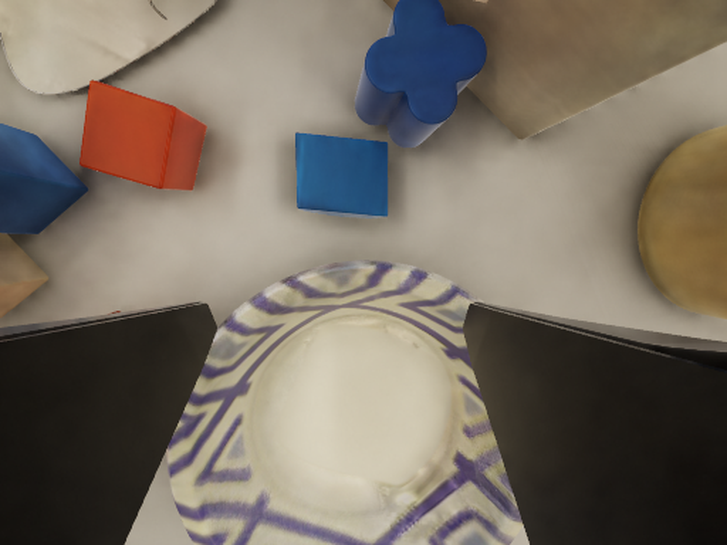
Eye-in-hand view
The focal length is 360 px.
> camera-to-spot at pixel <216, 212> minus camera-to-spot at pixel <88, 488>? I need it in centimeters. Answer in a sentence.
It's 10.2 centimeters farther away.
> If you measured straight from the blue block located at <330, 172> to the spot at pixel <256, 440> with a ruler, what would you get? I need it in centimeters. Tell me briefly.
roughly 12.6 centimeters
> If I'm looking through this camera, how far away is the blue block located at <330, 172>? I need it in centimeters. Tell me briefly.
Close to 14.9 centimeters.
